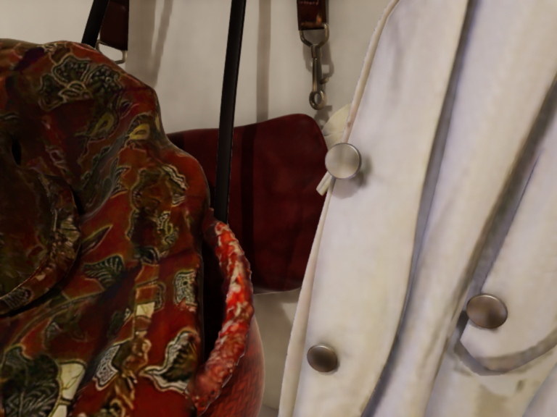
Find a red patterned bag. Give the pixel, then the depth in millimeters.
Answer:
[229, 276], 281 millimeters

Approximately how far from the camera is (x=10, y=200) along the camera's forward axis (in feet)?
0.985

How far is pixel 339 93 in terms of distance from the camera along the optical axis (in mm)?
384

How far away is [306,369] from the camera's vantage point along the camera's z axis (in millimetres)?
262

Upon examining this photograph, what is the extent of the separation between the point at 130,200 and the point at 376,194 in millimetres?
162

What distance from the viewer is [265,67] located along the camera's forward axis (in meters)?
0.400

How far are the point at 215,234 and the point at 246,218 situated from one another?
0.315 feet

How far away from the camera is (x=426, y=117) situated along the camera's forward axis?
0.667 ft

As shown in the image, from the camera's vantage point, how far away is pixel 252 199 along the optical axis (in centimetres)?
39.4

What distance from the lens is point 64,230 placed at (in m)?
0.291

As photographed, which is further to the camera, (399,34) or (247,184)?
(247,184)

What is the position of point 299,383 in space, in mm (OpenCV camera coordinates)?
(12, 99, 266)

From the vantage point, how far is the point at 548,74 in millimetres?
185

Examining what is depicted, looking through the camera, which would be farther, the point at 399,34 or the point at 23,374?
the point at 23,374

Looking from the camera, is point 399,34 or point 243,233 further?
point 243,233

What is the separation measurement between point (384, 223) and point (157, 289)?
0.465 feet

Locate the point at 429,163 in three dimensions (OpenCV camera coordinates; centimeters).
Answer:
(8.4, -2.5, 26.3)

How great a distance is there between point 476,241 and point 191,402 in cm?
16.5
